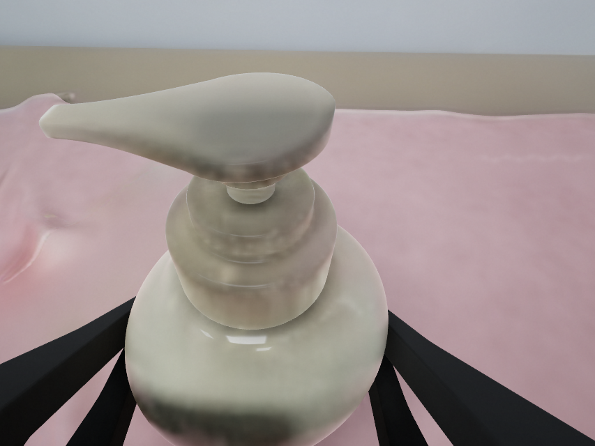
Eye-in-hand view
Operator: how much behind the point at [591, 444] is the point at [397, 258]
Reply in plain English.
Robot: The distance from the camera to the point at [397, 258] minus the distance to the point at [591, 444] comes out to 196 millimeters.
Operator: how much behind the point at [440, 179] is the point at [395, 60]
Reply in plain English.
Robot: The distance from the camera to the point at [395, 60] minus the distance to the point at [440, 179] comes out to 151 millimeters.
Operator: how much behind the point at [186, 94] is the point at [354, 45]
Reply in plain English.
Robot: The distance from the camera to the point at [354, 45] minus the distance to the point at [186, 94] comes out to 423 millimeters.
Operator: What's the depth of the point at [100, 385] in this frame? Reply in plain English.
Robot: From the viewpoint of this photo, the point at [100, 385] is 175 millimeters away.
